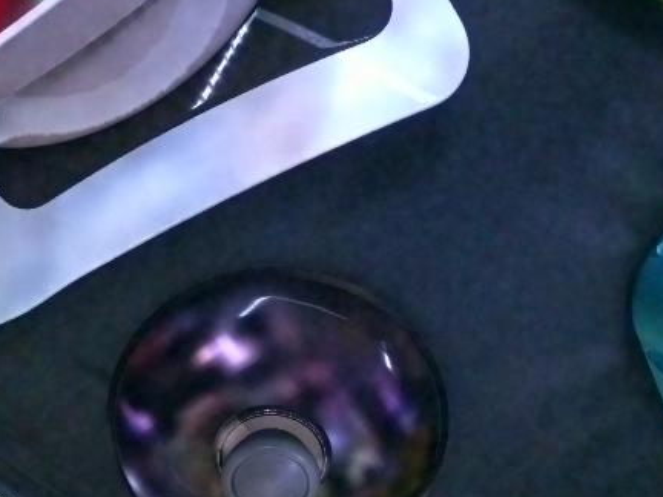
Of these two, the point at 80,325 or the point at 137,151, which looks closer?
the point at 137,151

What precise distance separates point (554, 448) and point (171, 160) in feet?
0.550

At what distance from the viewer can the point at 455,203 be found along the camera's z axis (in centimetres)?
13.6

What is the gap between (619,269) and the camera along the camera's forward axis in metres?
0.145

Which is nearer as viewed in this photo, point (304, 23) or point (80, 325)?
point (304, 23)

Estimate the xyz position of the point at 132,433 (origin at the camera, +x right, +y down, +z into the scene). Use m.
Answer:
(-0.062, 0.058, 0.119)

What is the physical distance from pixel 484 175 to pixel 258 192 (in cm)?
7.3

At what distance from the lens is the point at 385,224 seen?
0.134 metres

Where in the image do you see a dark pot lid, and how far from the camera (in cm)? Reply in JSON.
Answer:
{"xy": [278, 433], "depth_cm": 11.1}

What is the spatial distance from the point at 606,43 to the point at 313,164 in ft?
0.435

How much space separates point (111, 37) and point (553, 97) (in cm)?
14.3

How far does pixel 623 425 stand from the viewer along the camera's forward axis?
0.149 metres

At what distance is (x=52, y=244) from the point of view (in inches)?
3.59

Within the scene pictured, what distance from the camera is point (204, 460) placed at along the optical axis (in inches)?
4.65

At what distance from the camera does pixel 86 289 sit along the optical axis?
125 mm

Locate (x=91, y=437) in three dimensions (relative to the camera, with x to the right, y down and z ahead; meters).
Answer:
(-0.084, 0.066, 0.127)

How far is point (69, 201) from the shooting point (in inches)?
3.60
